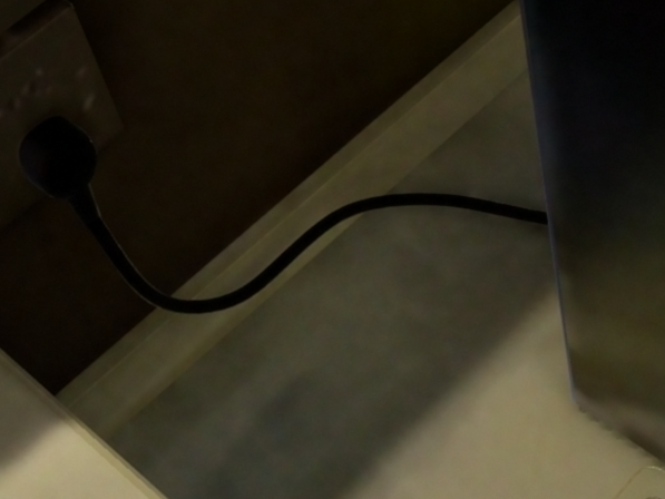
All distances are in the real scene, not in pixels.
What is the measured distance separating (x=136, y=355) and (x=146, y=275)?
0.160 ft

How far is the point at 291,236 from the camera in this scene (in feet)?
3.336

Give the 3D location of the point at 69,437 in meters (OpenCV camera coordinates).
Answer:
(-0.109, 0.077, 0.680)

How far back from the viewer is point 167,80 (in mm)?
888

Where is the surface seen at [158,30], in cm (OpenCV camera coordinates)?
(-9.1, -11.5, 86.4)

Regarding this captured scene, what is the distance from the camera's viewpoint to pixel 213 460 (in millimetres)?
966

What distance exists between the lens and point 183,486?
0.959 m

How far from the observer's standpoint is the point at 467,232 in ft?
3.400

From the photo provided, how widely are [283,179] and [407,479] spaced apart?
20.1 centimetres

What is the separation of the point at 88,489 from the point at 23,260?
0.244m

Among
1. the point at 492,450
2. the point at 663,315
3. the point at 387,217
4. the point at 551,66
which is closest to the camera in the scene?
the point at 551,66

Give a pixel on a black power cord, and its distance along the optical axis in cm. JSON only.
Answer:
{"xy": [380, 204], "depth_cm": 99.2}

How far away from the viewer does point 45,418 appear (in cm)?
68.8

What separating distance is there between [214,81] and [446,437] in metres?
0.243

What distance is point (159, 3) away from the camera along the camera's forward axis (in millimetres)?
855

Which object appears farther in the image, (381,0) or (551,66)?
(381,0)

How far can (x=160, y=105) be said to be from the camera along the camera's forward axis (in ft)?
2.933

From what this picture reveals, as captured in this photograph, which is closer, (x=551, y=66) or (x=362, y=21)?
(x=551, y=66)
